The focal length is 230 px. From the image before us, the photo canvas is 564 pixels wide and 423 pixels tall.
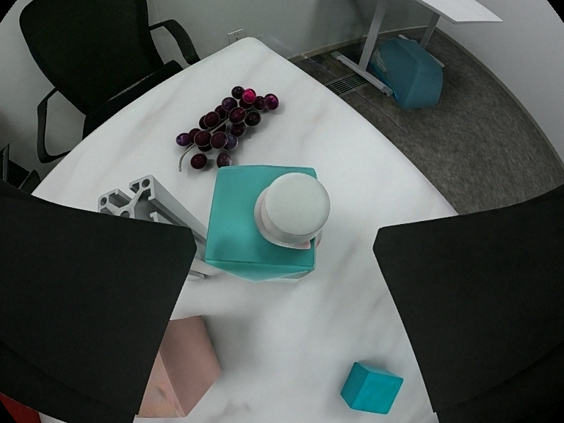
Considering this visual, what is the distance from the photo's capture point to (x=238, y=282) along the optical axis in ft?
0.72

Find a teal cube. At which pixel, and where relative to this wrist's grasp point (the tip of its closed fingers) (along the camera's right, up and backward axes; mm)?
(371,397), offset (75, -149, -55)

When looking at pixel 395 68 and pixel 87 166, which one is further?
pixel 395 68

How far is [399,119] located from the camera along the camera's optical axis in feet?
3.93

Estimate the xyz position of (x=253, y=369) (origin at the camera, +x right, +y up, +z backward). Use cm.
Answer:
(-2.7, -15.2, -19.0)

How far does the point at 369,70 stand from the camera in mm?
1350

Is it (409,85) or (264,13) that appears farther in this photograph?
(409,85)

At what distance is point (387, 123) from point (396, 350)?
128.2 cm

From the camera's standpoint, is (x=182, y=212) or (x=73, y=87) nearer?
(x=182, y=212)

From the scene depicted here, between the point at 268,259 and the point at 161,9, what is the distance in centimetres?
110.1

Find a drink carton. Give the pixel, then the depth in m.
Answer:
(240, 250), 0.103 m

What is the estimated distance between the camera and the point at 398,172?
0.850 feet

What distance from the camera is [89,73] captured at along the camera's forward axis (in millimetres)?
525

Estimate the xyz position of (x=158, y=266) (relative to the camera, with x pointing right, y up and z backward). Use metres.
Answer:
(-0.037, -0.016, -0.062)

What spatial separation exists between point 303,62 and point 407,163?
4.753ft

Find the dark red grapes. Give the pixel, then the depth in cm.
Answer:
(219,112), 26.7 cm

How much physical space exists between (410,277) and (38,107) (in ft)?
3.28

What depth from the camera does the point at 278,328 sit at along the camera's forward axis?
0.20 m

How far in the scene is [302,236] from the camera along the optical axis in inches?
3.55

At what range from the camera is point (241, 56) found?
0.33 metres
